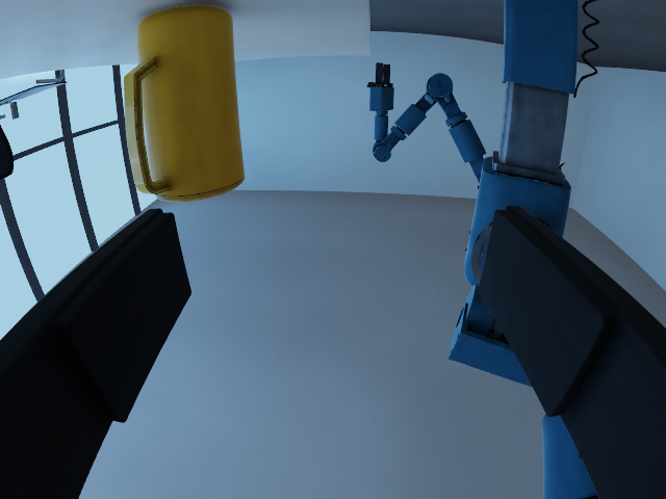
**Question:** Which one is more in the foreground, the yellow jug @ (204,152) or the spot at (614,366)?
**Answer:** In this photo, of the yellow jug @ (204,152) and the spot at (614,366), the one closer to the camera is the spot at (614,366).

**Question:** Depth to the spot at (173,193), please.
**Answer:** The camera depth at the spot at (173,193) is 0.42 metres.

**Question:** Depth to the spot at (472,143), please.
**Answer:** From the viewpoint of this photo, the spot at (472,143) is 0.98 metres away.

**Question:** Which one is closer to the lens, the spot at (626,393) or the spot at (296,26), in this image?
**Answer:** From the camera's viewpoint, the closer of the spot at (626,393) and the spot at (296,26) is the spot at (626,393).

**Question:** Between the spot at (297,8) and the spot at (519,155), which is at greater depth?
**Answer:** Of the spot at (297,8) and the spot at (519,155), the more remote from the camera is the spot at (519,155).

